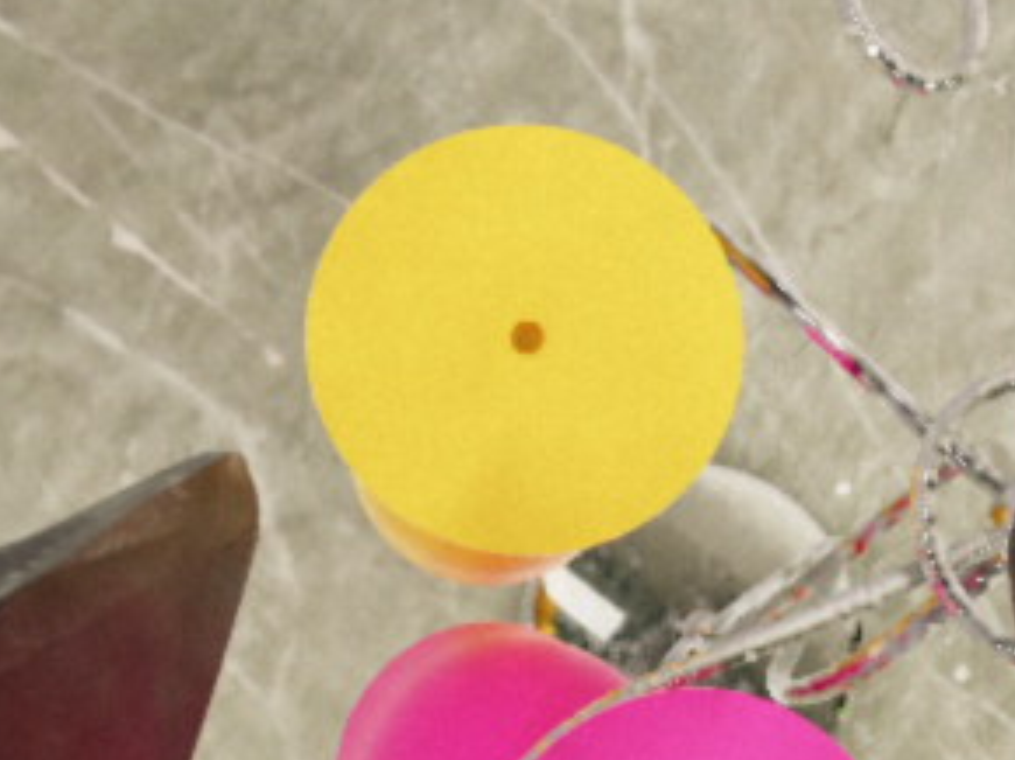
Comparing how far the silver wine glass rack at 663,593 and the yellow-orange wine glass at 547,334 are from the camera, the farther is the silver wine glass rack.
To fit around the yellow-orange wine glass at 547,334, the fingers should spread 0.075 meters.
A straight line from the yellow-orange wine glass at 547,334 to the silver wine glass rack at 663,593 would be 0.326 meters long.
